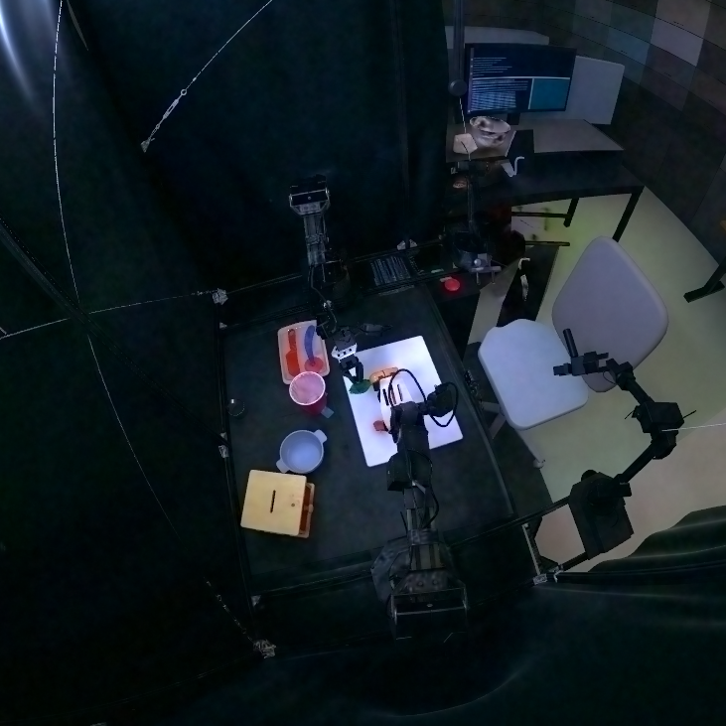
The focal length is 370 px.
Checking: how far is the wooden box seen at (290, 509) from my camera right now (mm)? Approximately 827 millimeters.
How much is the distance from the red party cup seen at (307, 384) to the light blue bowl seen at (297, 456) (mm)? approx 207 millimeters
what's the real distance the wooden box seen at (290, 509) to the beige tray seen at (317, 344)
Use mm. That's roughly 550 millimeters.
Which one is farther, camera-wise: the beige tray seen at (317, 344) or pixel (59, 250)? That would be the beige tray seen at (317, 344).
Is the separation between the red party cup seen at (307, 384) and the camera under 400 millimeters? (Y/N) N.
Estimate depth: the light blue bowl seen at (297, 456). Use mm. Somewhere near 1005 millimeters.
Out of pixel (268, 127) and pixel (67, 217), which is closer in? Pixel (67, 217) is nearer the lens.
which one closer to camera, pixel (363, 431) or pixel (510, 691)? I'd say pixel (510, 691).
